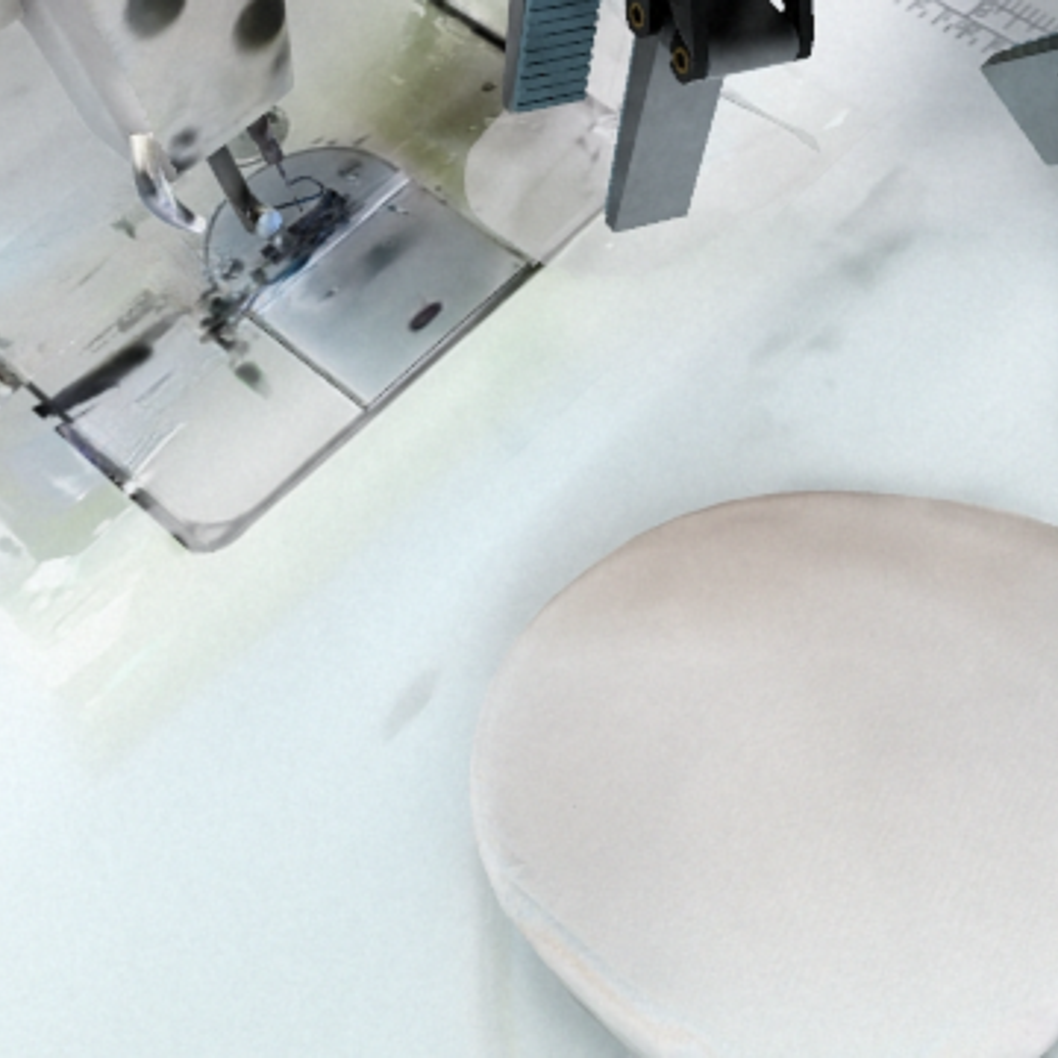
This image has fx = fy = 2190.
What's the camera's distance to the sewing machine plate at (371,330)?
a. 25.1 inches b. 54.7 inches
a. 25.1 inches
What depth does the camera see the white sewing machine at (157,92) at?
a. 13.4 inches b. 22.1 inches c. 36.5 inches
b. 22.1 inches
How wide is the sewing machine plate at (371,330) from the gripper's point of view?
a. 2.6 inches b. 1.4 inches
a. 2.6 inches
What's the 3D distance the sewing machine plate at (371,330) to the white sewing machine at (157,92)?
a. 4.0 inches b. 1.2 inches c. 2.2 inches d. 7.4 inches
a. 4.0 inches
